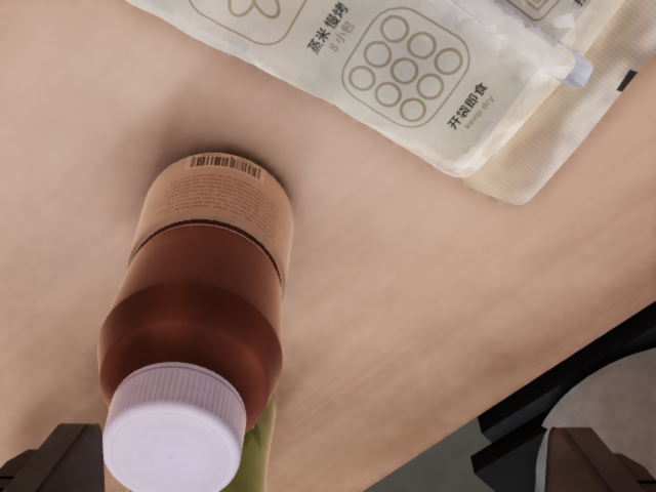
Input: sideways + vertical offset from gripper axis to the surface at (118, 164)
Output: Aligning the claw with the surface at (118, 164) in the end effector's frame takes 0.090 m left and 0.045 m up.
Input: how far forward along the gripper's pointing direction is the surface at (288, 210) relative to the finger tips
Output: Approximately 0.182 m.
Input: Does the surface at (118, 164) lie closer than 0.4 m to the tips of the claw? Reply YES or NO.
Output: YES.
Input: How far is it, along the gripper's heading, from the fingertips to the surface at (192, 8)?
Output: Roughly 0.140 m ahead of the tips.
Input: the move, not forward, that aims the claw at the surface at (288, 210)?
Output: Slide 0.015 m left and 0.026 m up.
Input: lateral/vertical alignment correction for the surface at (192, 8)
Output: The offset is 0.047 m left and 0.104 m up.
